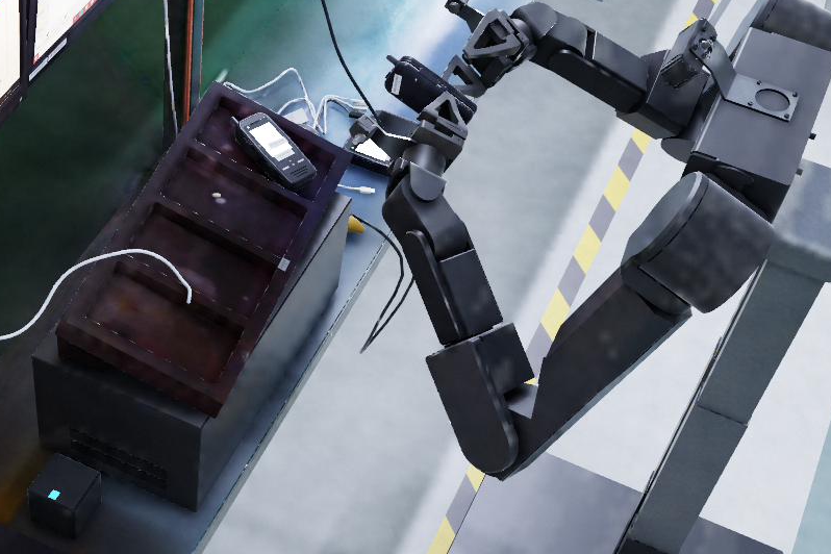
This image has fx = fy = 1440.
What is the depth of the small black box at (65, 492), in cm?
192.0
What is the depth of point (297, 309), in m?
1.982
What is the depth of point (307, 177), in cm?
197.3
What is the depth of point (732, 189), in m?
1.598
